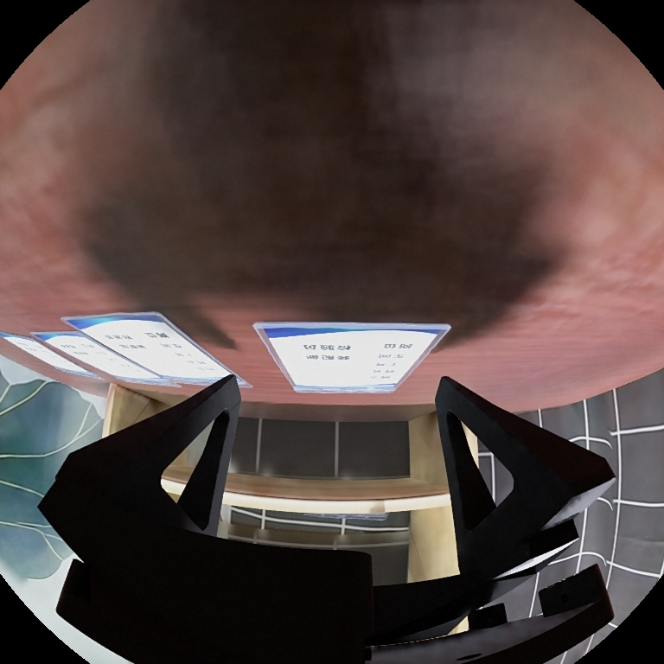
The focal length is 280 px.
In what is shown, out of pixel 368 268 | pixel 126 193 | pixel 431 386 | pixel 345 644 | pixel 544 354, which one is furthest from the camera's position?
pixel 431 386

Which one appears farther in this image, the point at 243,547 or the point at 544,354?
the point at 544,354

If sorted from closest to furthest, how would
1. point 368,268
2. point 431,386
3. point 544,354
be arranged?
1. point 368,268
2. point 544,354
3. point 431,386

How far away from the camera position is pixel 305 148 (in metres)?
0.04

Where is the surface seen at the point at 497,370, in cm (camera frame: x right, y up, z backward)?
(10.5, -2.4, -15.8)

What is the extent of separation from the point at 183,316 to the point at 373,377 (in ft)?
0.35

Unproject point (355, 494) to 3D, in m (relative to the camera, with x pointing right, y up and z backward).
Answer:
(0.023, -0.160, -0.247)

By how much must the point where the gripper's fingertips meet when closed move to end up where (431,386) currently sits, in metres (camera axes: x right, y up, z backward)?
(0.069, -0.015, -0.077)

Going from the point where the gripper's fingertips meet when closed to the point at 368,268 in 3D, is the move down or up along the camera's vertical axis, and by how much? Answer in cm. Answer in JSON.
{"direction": "up", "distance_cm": 3.9}

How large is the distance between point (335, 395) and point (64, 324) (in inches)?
7.74

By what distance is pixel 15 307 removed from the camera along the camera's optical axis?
8.3 cm

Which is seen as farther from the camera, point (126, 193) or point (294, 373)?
point (294, 373)

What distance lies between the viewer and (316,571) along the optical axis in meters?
0.03

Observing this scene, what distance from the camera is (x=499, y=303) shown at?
8.2 centimetres

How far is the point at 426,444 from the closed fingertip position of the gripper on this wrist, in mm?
284

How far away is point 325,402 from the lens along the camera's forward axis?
0.840 feet

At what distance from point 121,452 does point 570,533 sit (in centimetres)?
11.4

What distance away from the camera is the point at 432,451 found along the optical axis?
0.31 meters

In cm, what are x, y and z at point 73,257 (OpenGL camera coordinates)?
(-7.8, 2.3, -5.8)

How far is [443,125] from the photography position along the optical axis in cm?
3.3

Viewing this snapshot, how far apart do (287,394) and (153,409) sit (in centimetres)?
22.8

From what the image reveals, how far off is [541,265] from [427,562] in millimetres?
381

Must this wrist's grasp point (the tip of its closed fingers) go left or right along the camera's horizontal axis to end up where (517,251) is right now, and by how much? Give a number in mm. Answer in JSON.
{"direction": "right", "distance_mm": 44}

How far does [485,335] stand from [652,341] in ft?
0.58

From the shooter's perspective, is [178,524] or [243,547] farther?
[178,524]

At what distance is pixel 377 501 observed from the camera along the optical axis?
21.3cm

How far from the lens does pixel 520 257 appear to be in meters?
0.06
